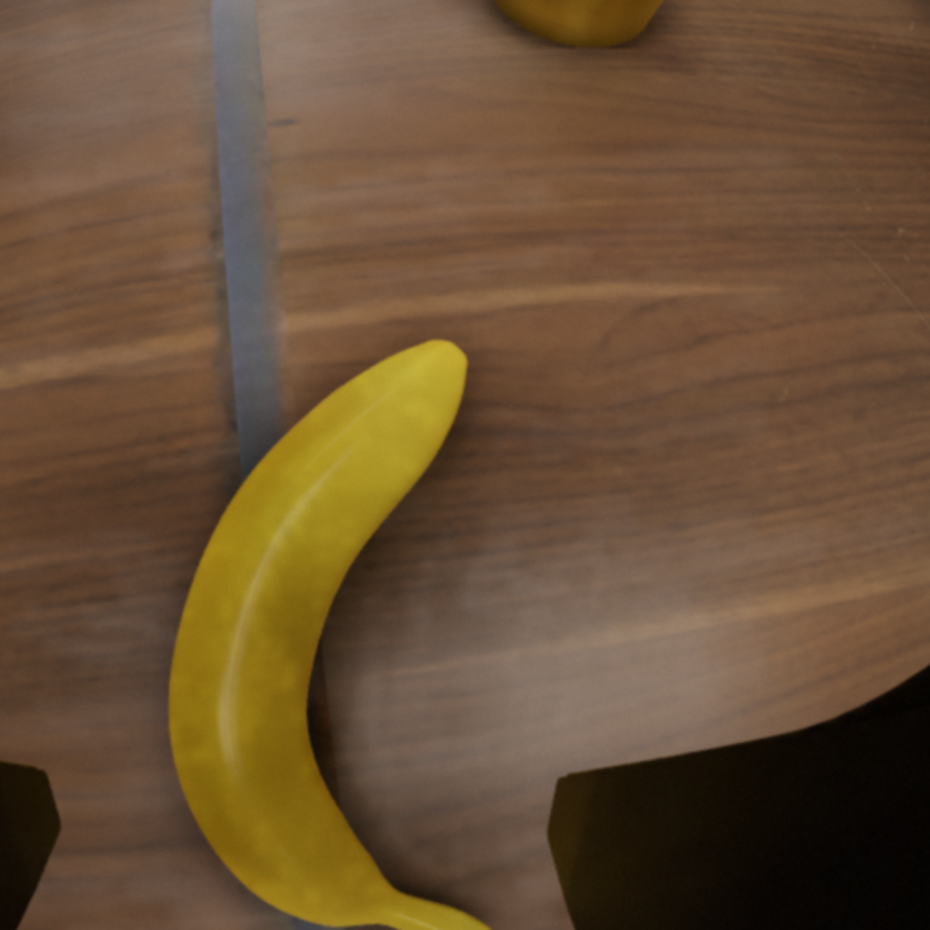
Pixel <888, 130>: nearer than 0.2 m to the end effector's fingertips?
No
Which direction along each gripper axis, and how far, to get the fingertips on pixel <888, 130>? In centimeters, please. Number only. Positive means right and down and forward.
[23.1, -14.2, 20.3]
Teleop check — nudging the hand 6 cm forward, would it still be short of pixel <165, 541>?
Yes
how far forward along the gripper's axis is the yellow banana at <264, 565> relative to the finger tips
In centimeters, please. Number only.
8.8
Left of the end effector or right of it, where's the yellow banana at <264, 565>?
left
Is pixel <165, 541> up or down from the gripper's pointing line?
down
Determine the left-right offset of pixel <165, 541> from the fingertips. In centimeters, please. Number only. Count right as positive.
-4.8
